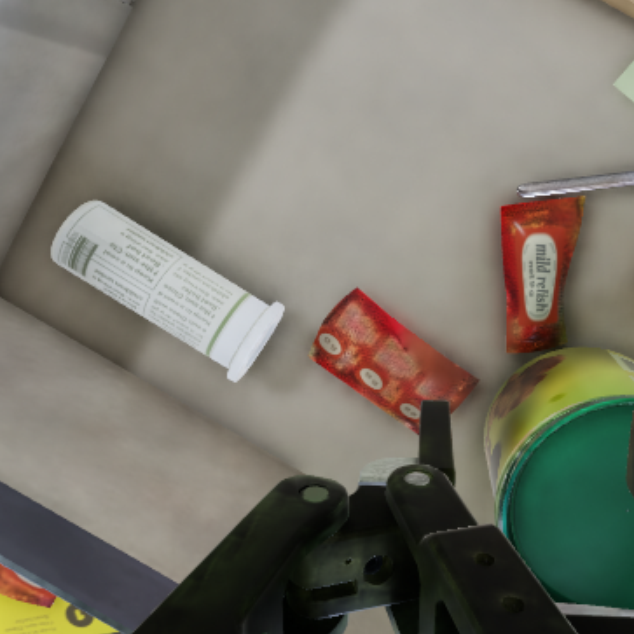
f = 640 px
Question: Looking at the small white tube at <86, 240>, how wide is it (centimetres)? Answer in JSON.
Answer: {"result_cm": 2.9}

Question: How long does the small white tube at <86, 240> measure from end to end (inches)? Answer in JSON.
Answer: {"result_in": 2.9}

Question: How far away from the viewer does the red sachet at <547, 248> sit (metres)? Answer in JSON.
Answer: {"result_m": 0.257}

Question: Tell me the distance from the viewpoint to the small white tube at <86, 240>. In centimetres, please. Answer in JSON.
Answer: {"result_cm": 24.5}

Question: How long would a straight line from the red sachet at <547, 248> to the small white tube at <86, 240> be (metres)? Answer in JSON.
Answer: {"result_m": 0.180}

